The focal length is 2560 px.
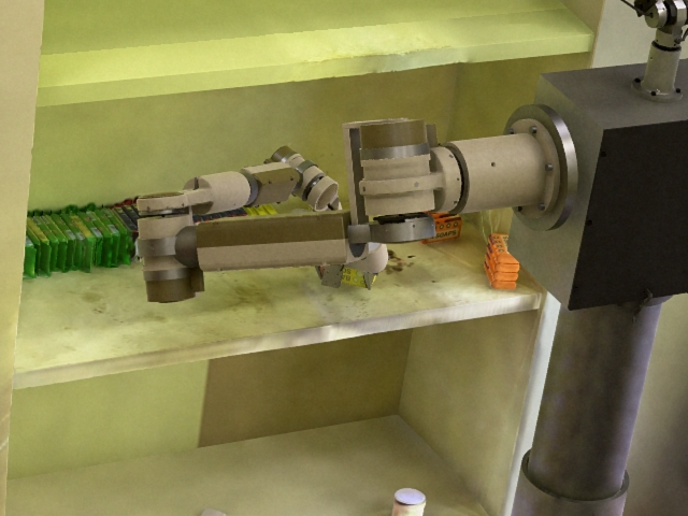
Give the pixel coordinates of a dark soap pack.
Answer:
(134,234)

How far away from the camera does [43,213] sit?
3.98 metres

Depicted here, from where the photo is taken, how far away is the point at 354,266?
3871 mm

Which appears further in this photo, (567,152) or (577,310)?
(577,310)

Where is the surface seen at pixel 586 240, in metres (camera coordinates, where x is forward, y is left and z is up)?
(3.333, -0.315, 0.023)

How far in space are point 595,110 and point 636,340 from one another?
36.7 centimetres

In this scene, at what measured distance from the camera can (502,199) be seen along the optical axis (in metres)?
3.29

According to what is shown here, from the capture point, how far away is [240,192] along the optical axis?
351.9cm

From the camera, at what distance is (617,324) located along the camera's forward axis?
347.1cm

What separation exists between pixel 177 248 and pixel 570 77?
563 millimetres

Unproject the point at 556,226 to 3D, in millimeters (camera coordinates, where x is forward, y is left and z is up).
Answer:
(3324, -275, 41)

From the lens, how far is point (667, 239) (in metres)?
3.40

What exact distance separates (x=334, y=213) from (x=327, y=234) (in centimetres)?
2.9

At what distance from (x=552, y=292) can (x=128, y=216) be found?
86.1 centimetres

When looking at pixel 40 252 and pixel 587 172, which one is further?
pixel 40 252

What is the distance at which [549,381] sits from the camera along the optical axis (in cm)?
357.4

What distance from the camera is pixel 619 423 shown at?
3.56 m

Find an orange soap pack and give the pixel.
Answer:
[497, 263]

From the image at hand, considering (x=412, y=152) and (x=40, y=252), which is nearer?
(x=412, y=152)
